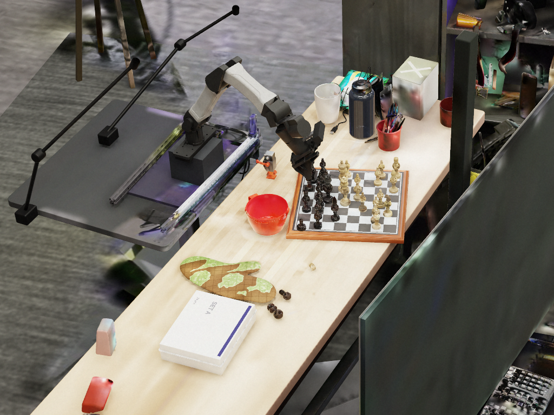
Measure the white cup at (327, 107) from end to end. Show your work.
Physical size: about 14.6 cm
Edge pixels: (327, 83), (327, 123)
Size in pixels = 123 - 83 = 40 px
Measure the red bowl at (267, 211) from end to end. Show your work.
Physical size: about 14.0 cm
Edge pixels: (245, 207), (286, 220)
Size in pixels = sqrt((286 - 245)^2 + (220 - 207)^2) = 43 px
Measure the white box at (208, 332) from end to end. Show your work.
Physical size: about 20.5 cm
Edge pixels: (180, 314), (237, 350)
Size in pixels = sqrt((237 - 180)^2 + (350 - 314)^2) = 67 px
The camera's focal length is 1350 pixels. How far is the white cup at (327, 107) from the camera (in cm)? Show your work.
Distance from the camera = focal length * physical size / size in pixels = 1350 * 14.6 / 40 = 492.8 cm
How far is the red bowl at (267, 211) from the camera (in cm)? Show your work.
Distance from the camera = focal length * physical size / size in pixels = 1350 * 14.0 / 43 = 439.5 cm
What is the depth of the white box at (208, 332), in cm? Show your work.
Distance from the camera = focal length * physical size / size in pixels = 1350 * 20.5 / 67 = 413.1 cm
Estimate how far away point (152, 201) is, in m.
4.772
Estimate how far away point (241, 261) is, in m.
4.279
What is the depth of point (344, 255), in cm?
427.7
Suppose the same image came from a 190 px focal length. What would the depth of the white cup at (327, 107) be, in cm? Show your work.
Distance from the camera = focal length * physical size / size in pixels = 190 * 14.6 / 40 = 69.3 cm
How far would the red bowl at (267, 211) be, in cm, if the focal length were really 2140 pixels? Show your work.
Distance from the camera = focal length * physical size / size in pixels = 2140 * 14.0 / 43 = 696.7 cm
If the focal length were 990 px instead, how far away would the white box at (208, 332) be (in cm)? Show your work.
Distance from the camera = focal length * physical size / size in pixels = 990 * 20.5 / 67 = 302.9 cm
